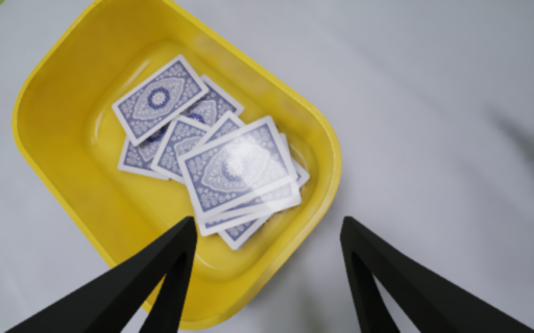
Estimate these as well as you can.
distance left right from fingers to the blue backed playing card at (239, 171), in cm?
Left: 2.3 cm.

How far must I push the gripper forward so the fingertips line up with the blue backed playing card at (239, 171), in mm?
81 mm.

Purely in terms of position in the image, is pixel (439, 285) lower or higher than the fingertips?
Lower.

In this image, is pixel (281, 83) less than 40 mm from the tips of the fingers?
No.

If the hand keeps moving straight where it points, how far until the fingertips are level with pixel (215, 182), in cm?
7.8 cm.

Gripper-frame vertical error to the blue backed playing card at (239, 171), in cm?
Down: 2.1 cm.

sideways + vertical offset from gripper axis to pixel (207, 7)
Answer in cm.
Left: 6.3 cm / up: 9.5 cm.

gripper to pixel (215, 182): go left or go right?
Left.

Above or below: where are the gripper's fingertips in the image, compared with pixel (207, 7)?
Below.

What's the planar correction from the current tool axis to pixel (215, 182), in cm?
Left: 4.3 cm / down: 3.0 cm.

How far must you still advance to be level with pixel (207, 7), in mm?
214 mm.

